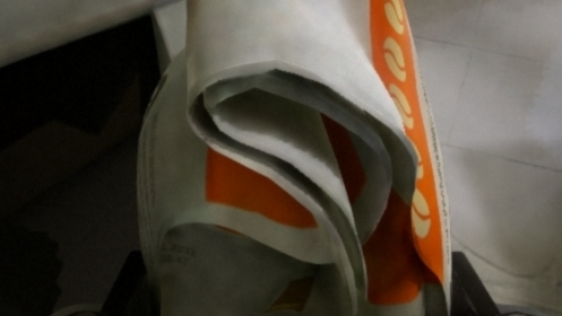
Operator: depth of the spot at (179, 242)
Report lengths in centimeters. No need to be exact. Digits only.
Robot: 15
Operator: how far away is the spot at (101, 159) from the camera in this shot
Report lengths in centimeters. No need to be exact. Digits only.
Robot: 28
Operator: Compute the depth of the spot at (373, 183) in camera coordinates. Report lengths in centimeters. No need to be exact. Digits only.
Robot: 12
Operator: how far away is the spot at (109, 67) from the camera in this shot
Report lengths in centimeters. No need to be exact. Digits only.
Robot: 25
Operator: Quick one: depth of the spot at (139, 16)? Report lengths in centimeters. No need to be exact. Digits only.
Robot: 25
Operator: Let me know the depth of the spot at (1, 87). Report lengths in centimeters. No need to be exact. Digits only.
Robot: 23
